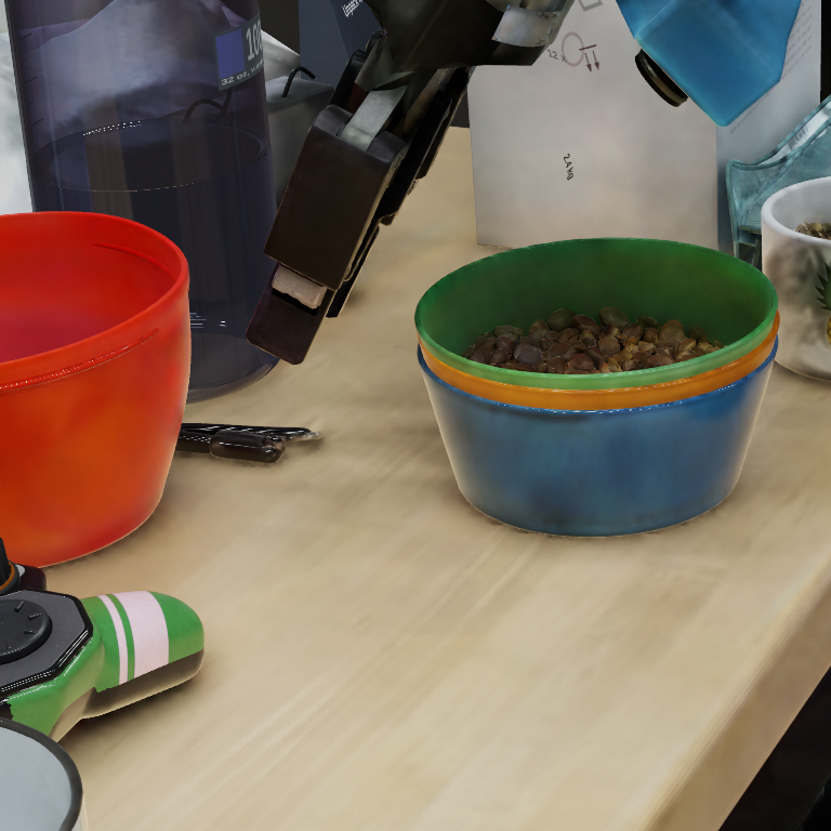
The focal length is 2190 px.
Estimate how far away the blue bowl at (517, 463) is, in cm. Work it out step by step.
Actual size ≈ 10.0 cm
Opposite edges: (443, 442), (752, 433)
Size in pixels = √((752 - 443)² + (442 - 433)²) = 309 px
Distance = focal length × actual size / size in pixels = 2190 × 10.0 / 309 = 70.9 cm
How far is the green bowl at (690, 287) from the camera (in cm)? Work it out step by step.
Actual size ≈ 11.9 cm
Opposite edges: (414, 313), (775, 313)
Size in pixels = 775 - 414 = 361 px
Distance = focal length × actual size / size in pixels = 2190 × 11.9 / 361 = 72.2 cm
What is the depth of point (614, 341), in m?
0.759
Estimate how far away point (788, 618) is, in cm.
65.1
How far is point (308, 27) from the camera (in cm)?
110.3
